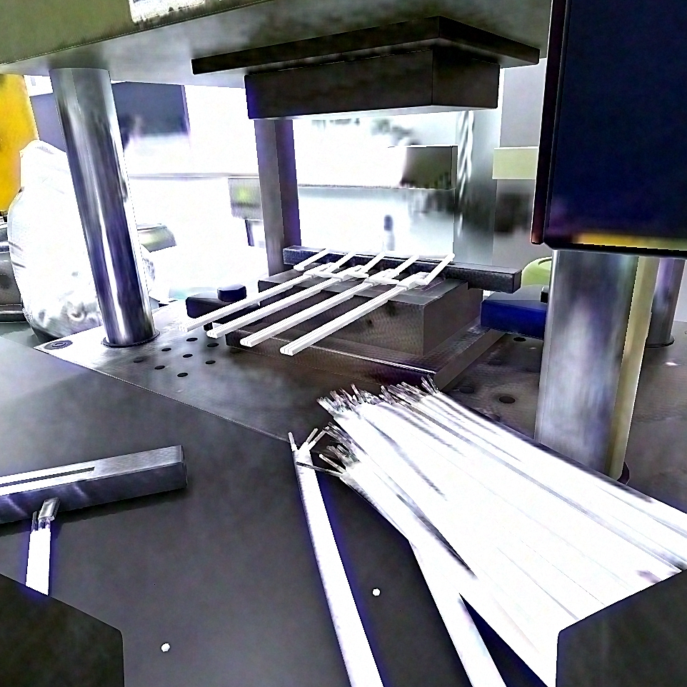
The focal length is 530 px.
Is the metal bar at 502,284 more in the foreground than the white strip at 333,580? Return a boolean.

false

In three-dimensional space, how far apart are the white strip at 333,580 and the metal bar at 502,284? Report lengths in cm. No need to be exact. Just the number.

25

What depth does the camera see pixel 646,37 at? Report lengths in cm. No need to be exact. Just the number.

10

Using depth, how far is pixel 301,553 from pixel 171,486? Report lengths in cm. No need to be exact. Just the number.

8

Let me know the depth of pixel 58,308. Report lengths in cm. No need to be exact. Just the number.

61

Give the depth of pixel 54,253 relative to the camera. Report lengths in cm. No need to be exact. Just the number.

61

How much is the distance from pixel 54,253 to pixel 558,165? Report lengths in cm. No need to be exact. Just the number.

63

